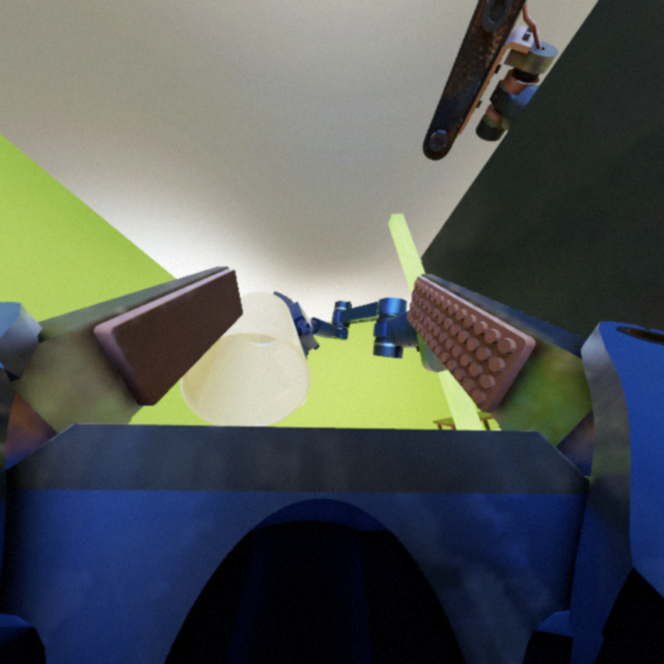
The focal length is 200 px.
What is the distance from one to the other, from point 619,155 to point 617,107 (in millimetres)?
27

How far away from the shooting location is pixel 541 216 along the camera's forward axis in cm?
16.2

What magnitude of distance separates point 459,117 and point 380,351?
0.443 m

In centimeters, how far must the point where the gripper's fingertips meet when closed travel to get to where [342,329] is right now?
70.1

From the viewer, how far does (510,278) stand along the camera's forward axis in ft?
0.633

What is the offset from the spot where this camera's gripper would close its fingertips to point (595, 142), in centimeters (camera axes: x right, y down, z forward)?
(17.4, -10.1, 3.0)

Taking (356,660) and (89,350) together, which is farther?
(89,350)

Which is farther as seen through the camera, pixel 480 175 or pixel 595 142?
pixel 480 175

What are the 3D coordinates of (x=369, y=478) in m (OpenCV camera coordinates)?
(0.003, 0.011, 0.015)

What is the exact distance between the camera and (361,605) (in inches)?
0.54

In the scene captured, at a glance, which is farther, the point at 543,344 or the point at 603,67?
the point at 603,67

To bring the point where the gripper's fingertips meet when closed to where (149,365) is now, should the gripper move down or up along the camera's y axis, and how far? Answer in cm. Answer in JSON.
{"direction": "down", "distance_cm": 2.9}

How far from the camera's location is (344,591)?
0.045 ft

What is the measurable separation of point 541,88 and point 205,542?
29.3 centimetres

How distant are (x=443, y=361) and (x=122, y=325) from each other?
0.079m

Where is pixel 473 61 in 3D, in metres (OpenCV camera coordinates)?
(0.163, -0.311, 0.228)

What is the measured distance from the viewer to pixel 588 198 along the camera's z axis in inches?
5.30

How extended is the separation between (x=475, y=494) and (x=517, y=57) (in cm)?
41.7

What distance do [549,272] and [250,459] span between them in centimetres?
24.3

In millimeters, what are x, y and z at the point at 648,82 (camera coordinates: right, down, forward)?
(171, -135, 107)

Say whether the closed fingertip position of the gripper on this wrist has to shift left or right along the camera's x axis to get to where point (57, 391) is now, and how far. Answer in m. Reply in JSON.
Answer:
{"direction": "left", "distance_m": 0.040}

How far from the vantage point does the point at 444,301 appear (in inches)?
2.43

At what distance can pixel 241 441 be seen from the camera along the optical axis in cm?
1.7

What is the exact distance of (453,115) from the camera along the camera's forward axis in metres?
0.269

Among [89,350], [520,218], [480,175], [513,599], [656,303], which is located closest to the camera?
[513,599]

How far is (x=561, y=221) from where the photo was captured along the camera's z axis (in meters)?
0.150

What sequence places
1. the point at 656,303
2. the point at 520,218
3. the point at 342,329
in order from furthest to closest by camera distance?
the point at 342,329 > the point at 520,218 > the point at 656,303
